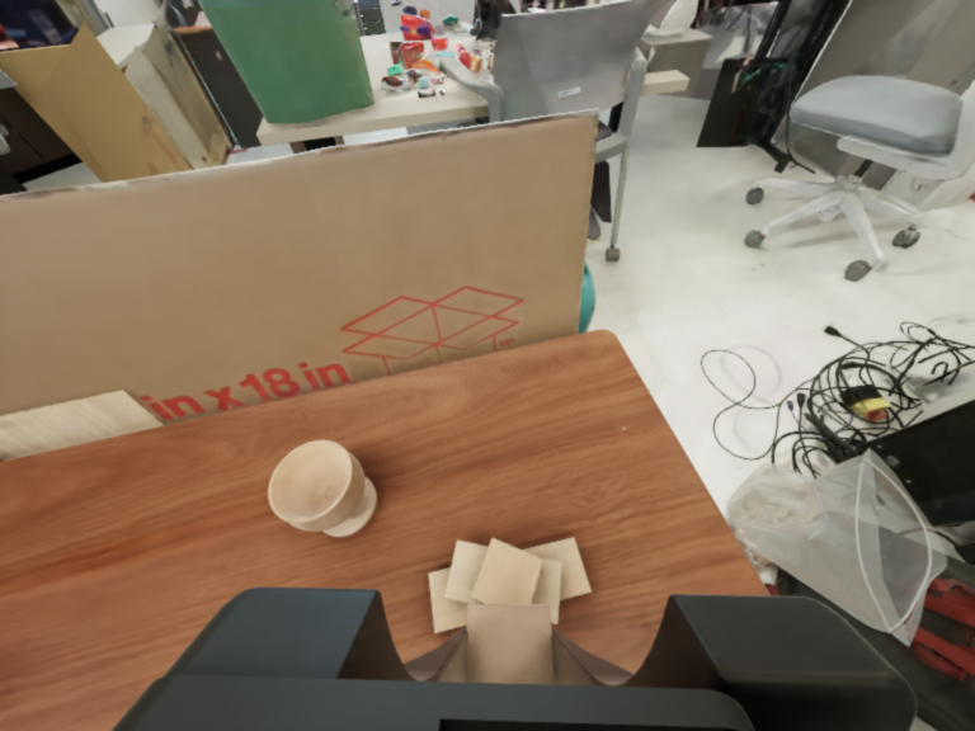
real distance the yellow blocky gadget at (872, 402) to the wooden goblet cup at (306, 503) (cm): 146
the wooden goblet cup at (306, 503) real-world length (cm): 7
the wooden block at (517, 585) vs the yellow blocky gadget nearer: wooden block
farther target (the wooden goblet cup at (306, 503), the grey chair at (578, 57)): grey chair
